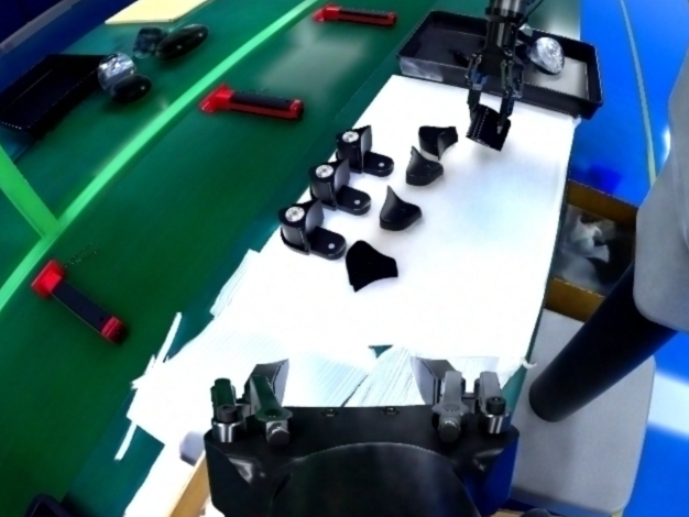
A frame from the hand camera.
camera to the black cap near (x=374, y=264) distance pls

562 mm

When you look at this picture and think about how far things are from the camera, which would you say is nearer, the black bracket near (x=307, y=230) or pixel (x=682, y=107)?

pixel (x=682, y=107)

How far is pixel (x=122, y=21) from me, looking through this camera?

1349 mm

Between pixel (x=122, y=21) and the black cap near (x=374, y=264), what's the distance?

1541 mm

Give me the range from the camera to pixel (x=428, y=2).

1175 mm

Quick one: how much further out is pixel (x=269, y=202) than pixel (x=336, y=507)?

627 mm

Tell me the distance between the camera and pixel (x=229, y=333).

555 mm

How much distance separates the camera from pixel (x=575, y=296)?

1066 mm

